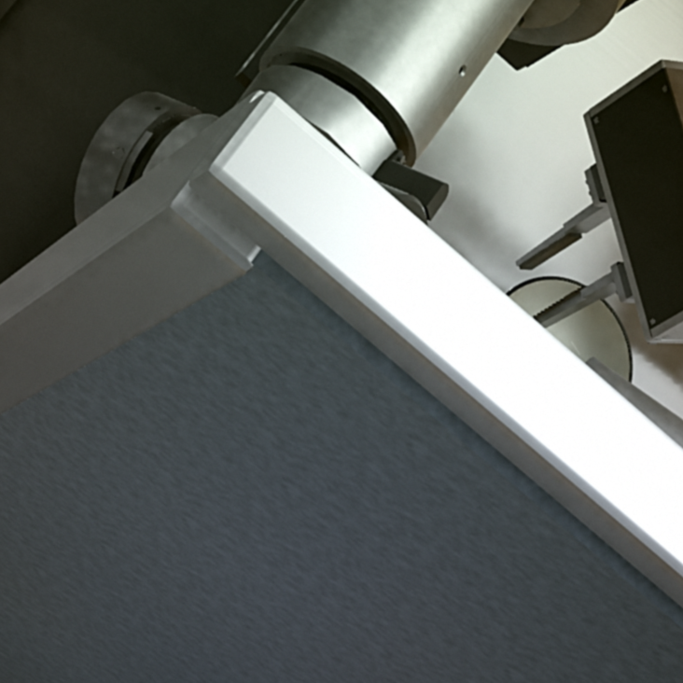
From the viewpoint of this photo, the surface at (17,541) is 112 centimetres away.
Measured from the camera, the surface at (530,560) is 78 centimetres away.
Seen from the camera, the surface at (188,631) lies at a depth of 108 centimetres.
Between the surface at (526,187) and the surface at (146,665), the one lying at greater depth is the surface at (526,187).
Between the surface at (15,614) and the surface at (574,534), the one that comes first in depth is the surface at (574,534).
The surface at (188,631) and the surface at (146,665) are 10 centimetres apart.
